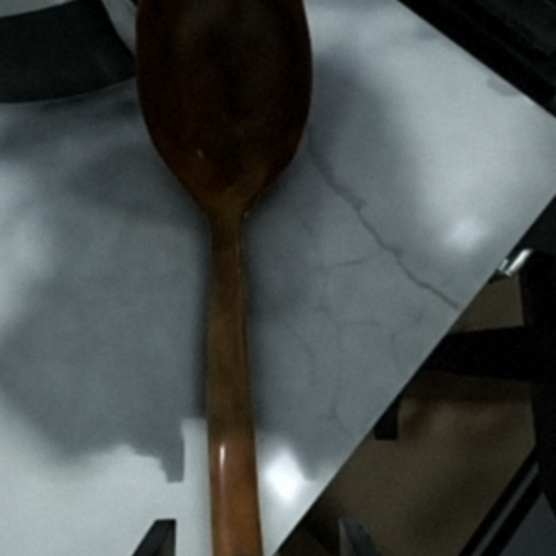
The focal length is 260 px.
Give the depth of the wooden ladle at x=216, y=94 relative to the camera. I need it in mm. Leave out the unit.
156

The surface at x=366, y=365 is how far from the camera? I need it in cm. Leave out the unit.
13.8

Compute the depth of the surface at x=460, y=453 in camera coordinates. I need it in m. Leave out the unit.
0.958

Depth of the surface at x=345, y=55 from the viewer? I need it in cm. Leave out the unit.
20.7

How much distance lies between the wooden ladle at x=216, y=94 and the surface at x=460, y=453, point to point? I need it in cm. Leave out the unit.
136.2

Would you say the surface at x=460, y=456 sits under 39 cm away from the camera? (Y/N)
N.

